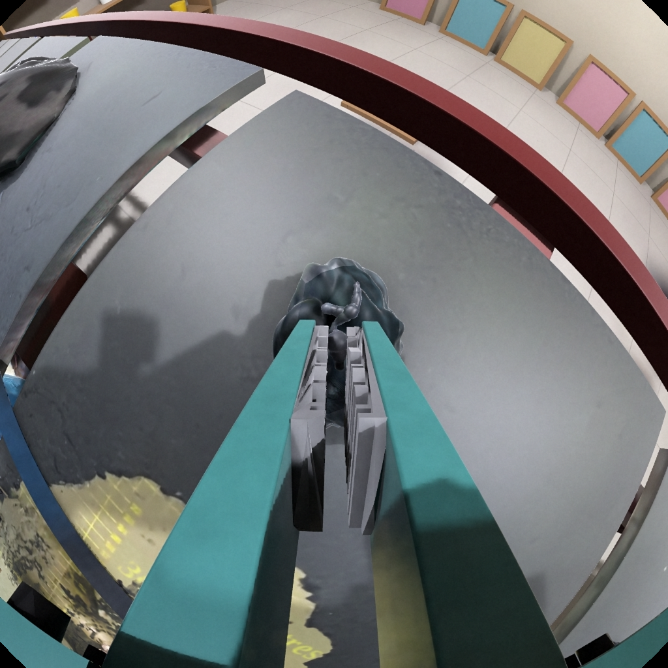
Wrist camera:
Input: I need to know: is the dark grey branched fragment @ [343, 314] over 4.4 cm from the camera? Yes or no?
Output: yes
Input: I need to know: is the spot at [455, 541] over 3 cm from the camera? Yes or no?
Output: no
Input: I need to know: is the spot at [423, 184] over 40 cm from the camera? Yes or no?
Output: no
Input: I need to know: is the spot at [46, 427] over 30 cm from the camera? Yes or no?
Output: no
